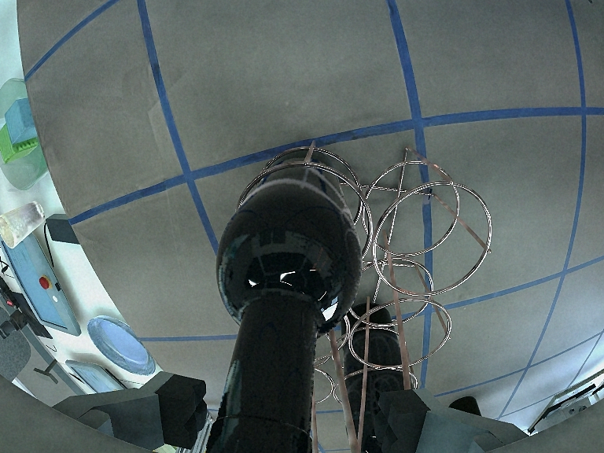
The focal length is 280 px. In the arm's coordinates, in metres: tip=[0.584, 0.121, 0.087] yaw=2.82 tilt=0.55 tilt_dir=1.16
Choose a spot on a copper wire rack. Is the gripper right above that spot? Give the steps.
Copper wire rack: pixel (351, 428)
Where the gripper would land: (296, 367)
Offset right in the picture ≈ 0.027 m
Offset up in the picture ≈ -0.032 m
Picture right, in the arm's axes = (cos(yaw), sin(yaw)) = (cos(2.82), sin(2.82)) = (-0.949, 0.316)
Picture up, in the arm's axes = (-sin(yaw), cos(yaw)) = (-0.316, -0.949)
Move = offset right × picture right + offset up × picture up = 0.027 × (-0.949, 0.316) + (-0.032) × (-0.316, -0.949) = (-0.016, 0.039) m
Target = tip + move = (0.584, 0.121) + (-0.016, 0.039) = (0.568, 0.160) m
Length of the move = √((-0.016)² + 0.039²) = 0.042 m
Lined up (within 0.02 m)? 0.042 ≥ 0.02, so no
